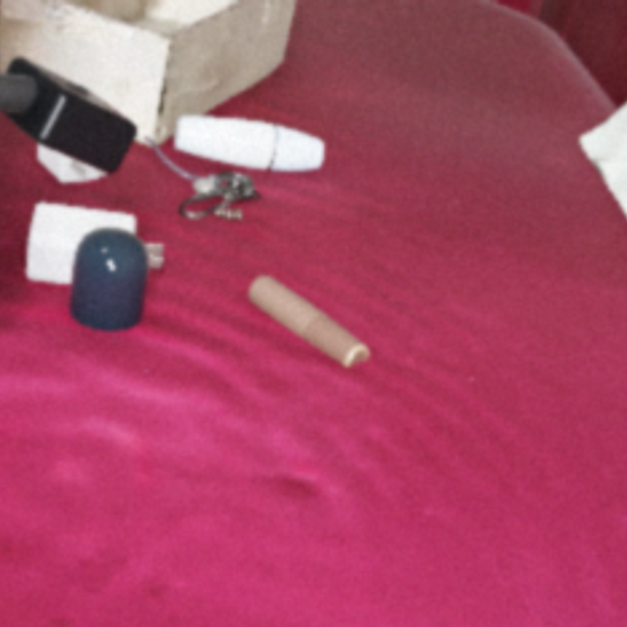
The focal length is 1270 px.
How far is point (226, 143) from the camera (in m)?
0.760
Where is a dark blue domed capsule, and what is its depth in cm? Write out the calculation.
Position in the image: (105, 261)
Endpoints: (103, 331), (115, 227)
Size in the image = √((115 - 103)² + (331 - 227)²) = 105 px
Real size ≈ 4.8 cm
Distance = focal length · real size / size in the image = 1270 · 4.8 / 105 = 58.1 cm
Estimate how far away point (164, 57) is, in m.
0.749
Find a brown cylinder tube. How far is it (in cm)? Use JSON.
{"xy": [269, 293], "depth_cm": 62.3}
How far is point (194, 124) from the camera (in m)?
0.757
